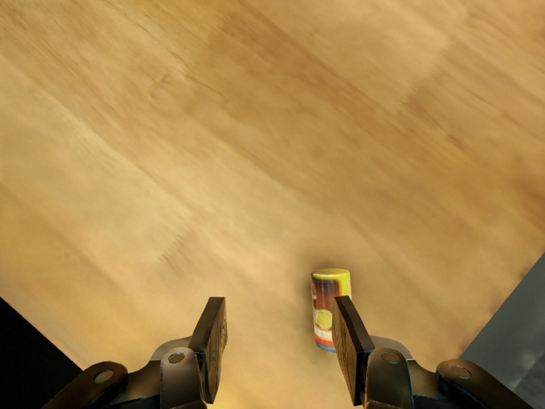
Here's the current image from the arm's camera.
Tell me how far into the scene the spot at pixel (428, 244) sits, measured from the camera. (Unit: cm) No need to be exact.
=> 22 centimeters
Roughly how far is the spot at pixel (458, 45) from the spot at pixel (428, 244) in the actual scene, in cm? No need to be exact.
=> 15 centimeters
In this picture, how far from the camera is the spot at pixel (458, 45), in cm? No need to be exact.
=> 23 centimeters
What's the camera depth reading for the spot at pixel (539, 255), in cm? No need to be exact.
=> 22 centimeters
Quick one: depth of the spot at pixel (91, 96), in cm? No need to be exact.
=> 24 centimeters
distance from camera to the spot at pixel (375, 130), in cm? No need to be exact.
=> 23 centimeters
